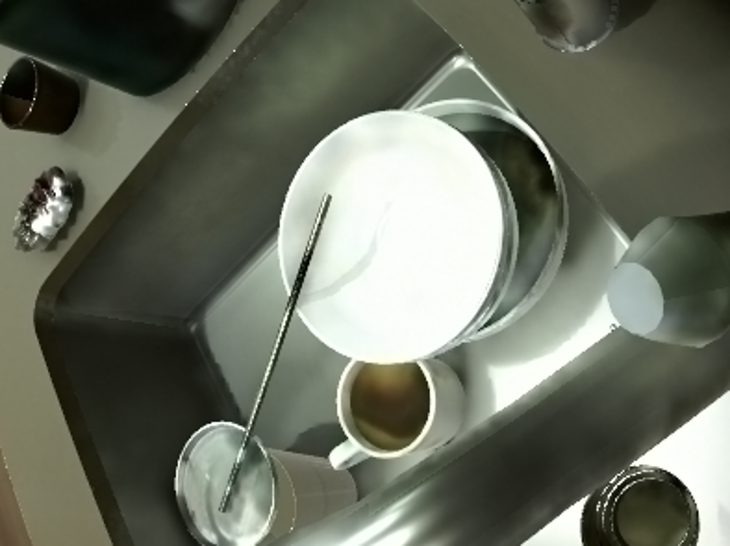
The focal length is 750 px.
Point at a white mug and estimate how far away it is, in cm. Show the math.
Location: (369, 409)
Opposite edges: (339, 414), (464, 411)
Size in the image = √((464 - 339)² + (414 - 411)²) = 125 px
Actual size ≈ 9.3 cm
Distance from the camera = focal length × actual size / size in the image = 750 × 9.3 / 125 = 55.8 cm
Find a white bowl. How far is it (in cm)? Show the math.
Location: (432, 254)
Opposite edges: (351, 357), (431, 116)
Size in the image = √((431 - 351)² + (357 - 116)²) = 254 px
Actual size ≈ 16.2 cm
Distance from the camera = focal length × actual size / size in the image = 750 × 16.2 / 254 = 47.8 cm
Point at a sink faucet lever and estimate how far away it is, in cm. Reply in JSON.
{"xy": [692, 302], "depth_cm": 9.6}
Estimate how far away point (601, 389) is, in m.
0.156
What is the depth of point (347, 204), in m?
0.527
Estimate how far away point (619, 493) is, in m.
0.510
